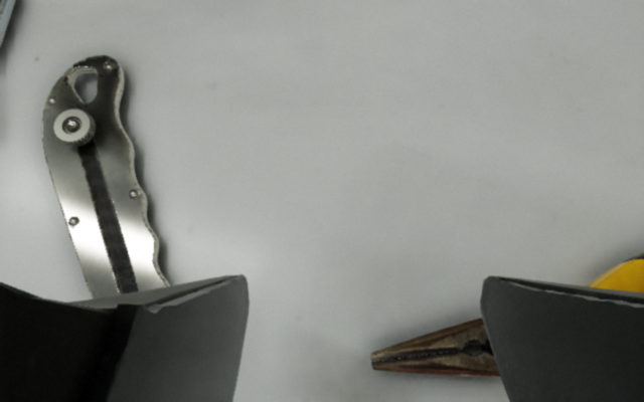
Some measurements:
To grasp the silver utility knife at 79,167, the jaws have to slide left.
Compared with the fingertips, the spot at 346,375 sits off to the side by 2 millimetres to the left.
Relative to the jaws, the side-to-side position of the spot at 455,117 is 46 millimetres to the right.
The horizontal offset in the image from the tool tip to the spot at 484,68 is 61 millimetres to the right.
